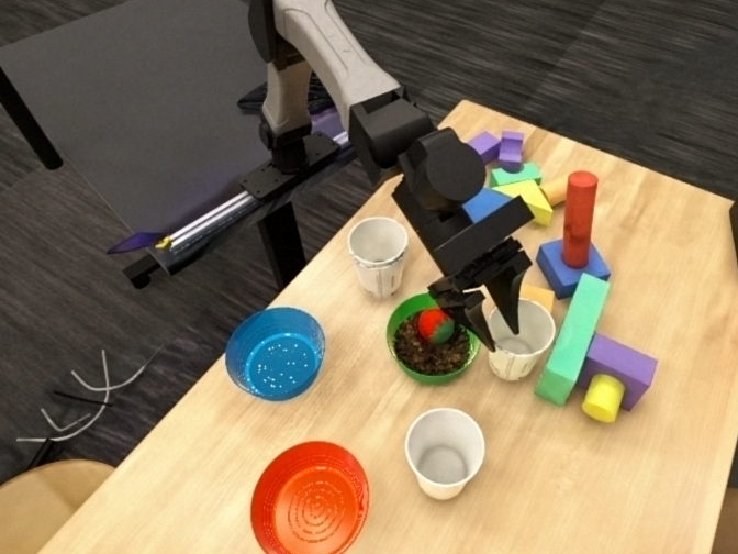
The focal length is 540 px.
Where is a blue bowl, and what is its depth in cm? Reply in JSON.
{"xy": [261, 362], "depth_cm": 69.7}
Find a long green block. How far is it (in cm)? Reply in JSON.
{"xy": [590, 299], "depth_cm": 68.2}
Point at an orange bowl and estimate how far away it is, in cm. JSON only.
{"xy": [290, 494], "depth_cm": 59.7}
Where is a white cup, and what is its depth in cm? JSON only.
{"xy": [388, 240], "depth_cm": 75.9}
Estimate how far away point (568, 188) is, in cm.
69.2
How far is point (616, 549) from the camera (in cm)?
57.1
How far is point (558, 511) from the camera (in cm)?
59.3
